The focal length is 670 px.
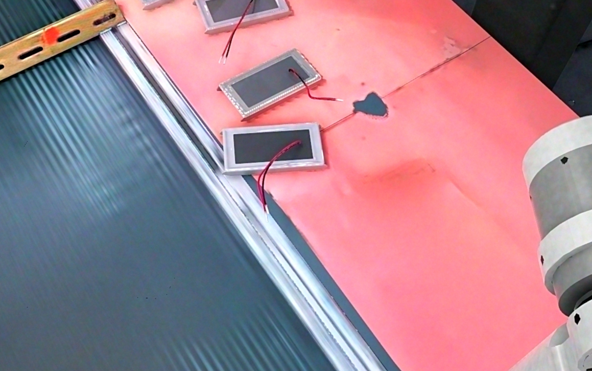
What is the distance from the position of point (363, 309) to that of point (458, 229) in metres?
0.143

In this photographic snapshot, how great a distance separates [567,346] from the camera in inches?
11.55

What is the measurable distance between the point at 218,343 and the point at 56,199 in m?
0.244

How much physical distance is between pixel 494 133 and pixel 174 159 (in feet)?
1.234

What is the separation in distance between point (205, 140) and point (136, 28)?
0.200m

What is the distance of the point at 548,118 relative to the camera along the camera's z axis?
806 millimetres

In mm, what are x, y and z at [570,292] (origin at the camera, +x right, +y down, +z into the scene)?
(114, 45, 277)

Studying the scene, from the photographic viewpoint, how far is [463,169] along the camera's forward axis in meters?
0.764

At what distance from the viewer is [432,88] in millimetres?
824

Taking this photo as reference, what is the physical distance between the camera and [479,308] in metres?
0.676

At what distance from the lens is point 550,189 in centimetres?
29.6

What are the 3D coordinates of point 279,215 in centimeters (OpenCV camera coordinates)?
(-1.8, 3.3, 72.4)

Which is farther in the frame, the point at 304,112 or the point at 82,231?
the point at 304,112

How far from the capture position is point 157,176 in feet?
2.461

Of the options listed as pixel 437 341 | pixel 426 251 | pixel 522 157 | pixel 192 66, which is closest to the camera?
pixel 437 341

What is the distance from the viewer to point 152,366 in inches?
25.18

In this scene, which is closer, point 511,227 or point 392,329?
point 392,329
